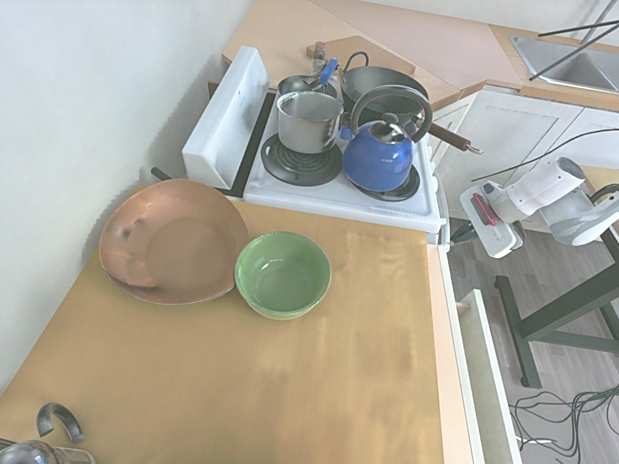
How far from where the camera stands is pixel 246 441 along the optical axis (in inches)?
17.80

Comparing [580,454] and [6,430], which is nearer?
[6,430]

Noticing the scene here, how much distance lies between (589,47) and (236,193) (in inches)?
77.36

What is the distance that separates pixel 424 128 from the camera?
681mm

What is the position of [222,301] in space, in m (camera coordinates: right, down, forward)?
(-0.154, 0.124, 0.573)

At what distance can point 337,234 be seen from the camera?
696mm

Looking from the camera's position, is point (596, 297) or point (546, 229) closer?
point (596, 297)

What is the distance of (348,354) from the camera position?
0.542m

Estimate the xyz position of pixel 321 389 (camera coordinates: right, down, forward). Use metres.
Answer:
(0.018, 0.246, 0.504)

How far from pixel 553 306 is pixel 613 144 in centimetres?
77.6

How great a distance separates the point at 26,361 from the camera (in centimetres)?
48.1

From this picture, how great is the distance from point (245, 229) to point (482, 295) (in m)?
1.533

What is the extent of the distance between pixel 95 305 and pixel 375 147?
23.52 inches

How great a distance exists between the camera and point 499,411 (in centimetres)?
70.3

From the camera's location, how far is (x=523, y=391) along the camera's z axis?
4.639 feet

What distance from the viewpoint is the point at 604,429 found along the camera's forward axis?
1358 mm

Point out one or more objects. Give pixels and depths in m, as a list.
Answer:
- green bowl [294,273]: 0.619 m
- steel saucepan [301,117]: 0.852 m
- copper coloured dish [165,225]: 0.654 m
- blue kettle [371,154]: 0.679 m
- curved silver handle [63,414]: 0.424 m
